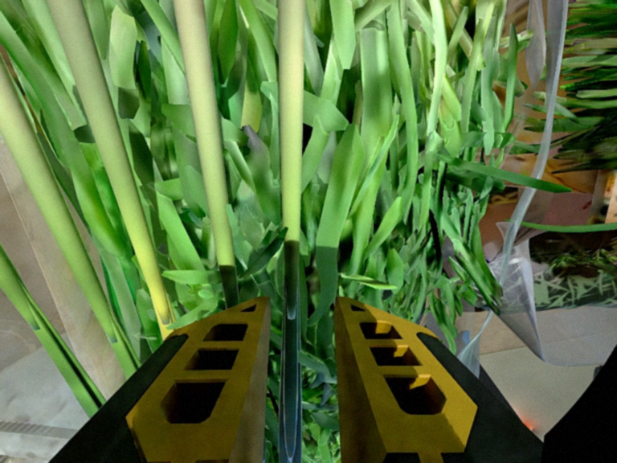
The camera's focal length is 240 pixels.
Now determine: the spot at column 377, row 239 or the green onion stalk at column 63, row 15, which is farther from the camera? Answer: The spot at column 377, row 239
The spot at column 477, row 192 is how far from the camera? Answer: About 148 millimeters
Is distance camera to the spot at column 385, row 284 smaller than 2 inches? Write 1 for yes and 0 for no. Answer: 0
